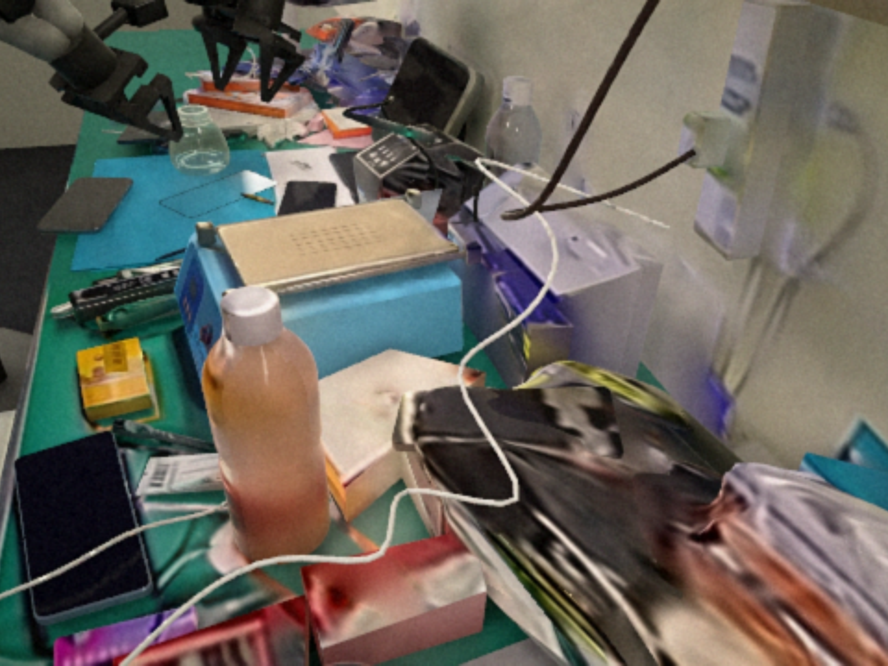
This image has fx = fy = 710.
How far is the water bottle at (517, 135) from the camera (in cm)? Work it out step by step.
Actual size ≈ 5.9 cm
Endpoints: (486, 131), (541, 138)
Size in pixels = √((541 - 486)² + (138 - 131)²) = 55 px
Depth = focal length × actual size / size in pixels = 710 × 5.9 / 55 = 76.2 cm
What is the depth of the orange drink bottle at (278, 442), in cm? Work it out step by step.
Actual size ≈ 6.2 cm
Endpoints: (218, 452), (321, 436)
Size in pixels = √((321 - 218)² + (452 - 436)²) = 104 px
Depth = focal length × actual size / size in pixels = 710 × 6.2 / 104 = 42.3 cm
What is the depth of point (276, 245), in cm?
64.4
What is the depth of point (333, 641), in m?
0.415
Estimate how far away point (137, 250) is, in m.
0.822
